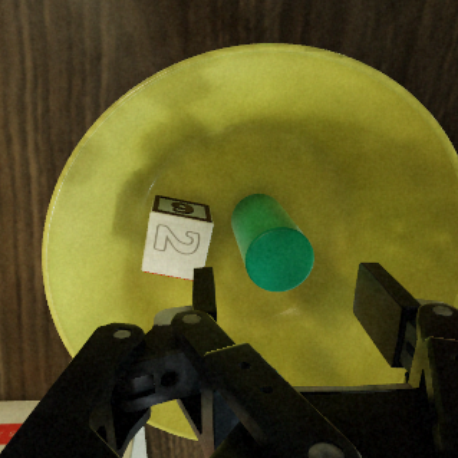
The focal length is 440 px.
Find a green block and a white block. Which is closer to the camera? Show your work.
Green block: pixel (289, 260), depth ≈ 18.1 cm
White block: pixel (190, 231), depth ≈ 20.6 cm
Depths: 18.1 < 20.6
Closer: green block
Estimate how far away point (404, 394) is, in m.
0.096
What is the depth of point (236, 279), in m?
0.250
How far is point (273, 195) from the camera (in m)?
0.232
